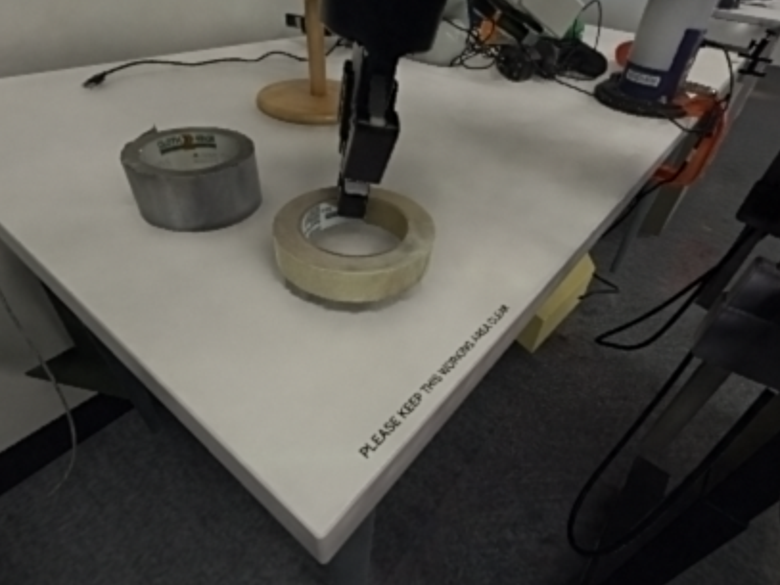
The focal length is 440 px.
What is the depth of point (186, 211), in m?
0.34
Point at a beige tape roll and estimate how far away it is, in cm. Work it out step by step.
Location: (374, 279)
Opposite edges: (274, 243), (435, 243)
Span in pixels = 435 - 274 = 161 px
Real span ≈ 10.8 cm
Depth = focal length × real span / span in pixels = 440 × 10.8 / 161 = 29.5 cm
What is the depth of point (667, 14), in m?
0.62
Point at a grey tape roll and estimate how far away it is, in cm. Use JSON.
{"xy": [217, 181], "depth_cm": 33.8}
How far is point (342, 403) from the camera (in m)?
0.24
